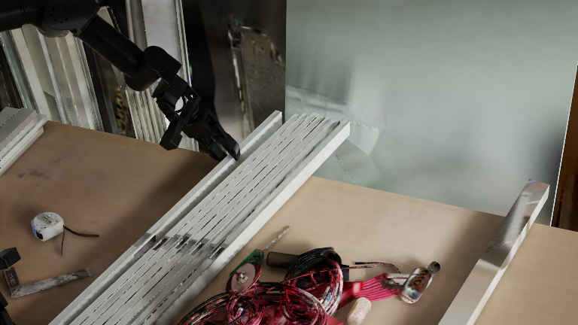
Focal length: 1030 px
What's the range from the camera to the white tape measure seen at (x=47, y=224)? [m] A rough figure will do.
=> 2.5
Which one is more distant from the lens: the point at (x=567, y=115) or the white profile seen at (x=79, y=320)?
=> point at (x=567, y=115)
Give me the depth of the point at (x=141, y=80). [m] A rough figure will do.
=> 2.6
